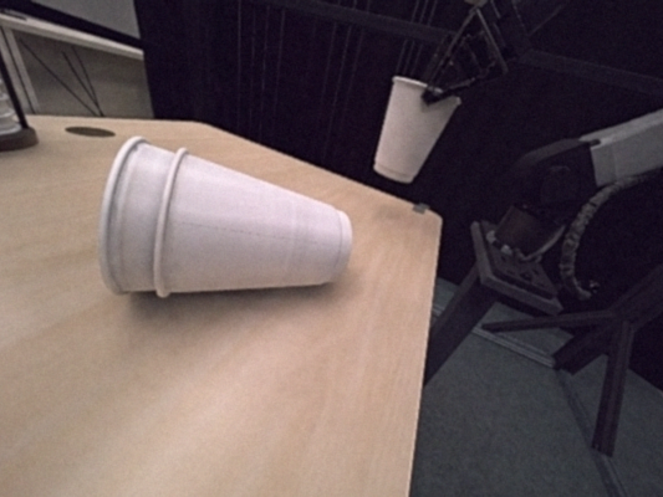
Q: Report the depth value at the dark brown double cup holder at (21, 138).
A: Roughly 271 millimeters.
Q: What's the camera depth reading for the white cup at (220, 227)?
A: Roughly 125 millimeters.
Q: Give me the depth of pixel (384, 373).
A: Roughly 143 millimeters.
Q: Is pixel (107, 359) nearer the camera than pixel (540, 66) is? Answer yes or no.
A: Yes.
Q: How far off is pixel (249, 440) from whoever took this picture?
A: Roughly 105 millimeters.
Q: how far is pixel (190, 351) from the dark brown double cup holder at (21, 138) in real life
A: Roughly 334 millimeters.
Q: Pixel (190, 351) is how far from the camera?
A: Roughly 132 millimeters.
